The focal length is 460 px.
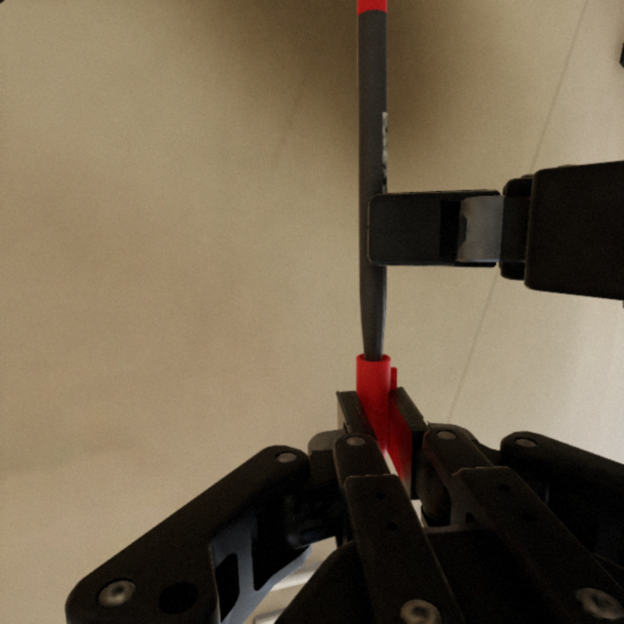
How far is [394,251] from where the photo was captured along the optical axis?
139mm

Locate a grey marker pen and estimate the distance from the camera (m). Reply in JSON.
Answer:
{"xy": [377, 110], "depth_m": 0.138}

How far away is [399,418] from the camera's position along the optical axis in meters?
0.14

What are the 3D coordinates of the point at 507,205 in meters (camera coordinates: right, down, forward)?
(0.049, -0.027, 0.114)

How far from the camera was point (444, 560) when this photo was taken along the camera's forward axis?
3.15 inches

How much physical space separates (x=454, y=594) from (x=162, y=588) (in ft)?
0.15

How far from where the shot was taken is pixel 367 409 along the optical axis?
0.15 meters

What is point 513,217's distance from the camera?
0.374 ft

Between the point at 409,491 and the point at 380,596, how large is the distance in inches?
2.78

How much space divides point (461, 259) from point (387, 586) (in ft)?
0.28

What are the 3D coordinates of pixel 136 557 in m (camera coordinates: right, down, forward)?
(-0.030, 0.042, 0.078)

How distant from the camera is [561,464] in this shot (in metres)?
0.10

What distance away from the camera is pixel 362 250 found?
0.484ft

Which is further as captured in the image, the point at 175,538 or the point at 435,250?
the point at 435,250

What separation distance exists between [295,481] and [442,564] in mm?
37

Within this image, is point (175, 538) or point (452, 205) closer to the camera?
point (175, 538)

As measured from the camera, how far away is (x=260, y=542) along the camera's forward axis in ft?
0.37

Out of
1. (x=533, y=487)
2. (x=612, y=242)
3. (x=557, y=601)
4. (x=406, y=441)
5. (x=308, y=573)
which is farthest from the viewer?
(x=308, y=573)
